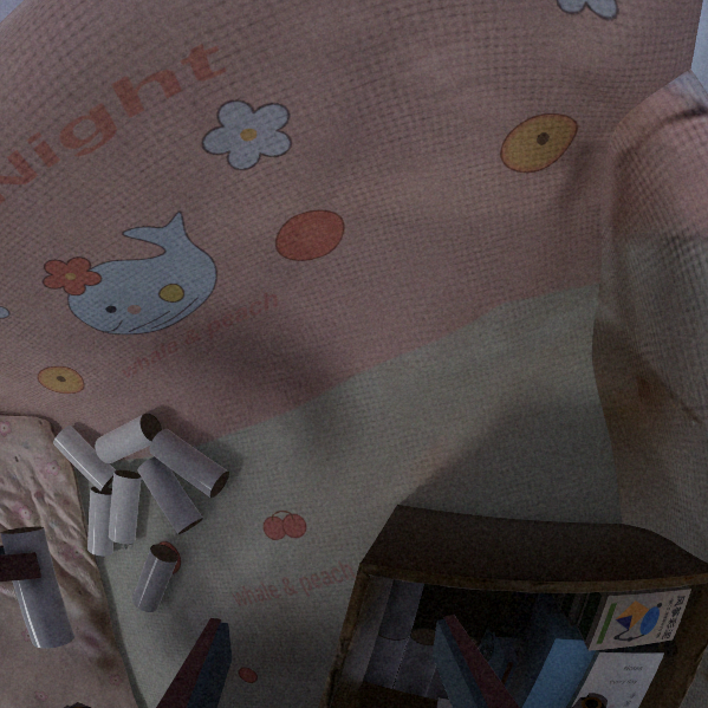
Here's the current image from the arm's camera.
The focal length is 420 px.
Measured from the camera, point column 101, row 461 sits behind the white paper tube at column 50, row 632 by 12 inches.
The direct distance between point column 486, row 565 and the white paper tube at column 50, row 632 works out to 14 inches.
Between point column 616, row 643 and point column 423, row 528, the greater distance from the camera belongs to point column 423, row 528.
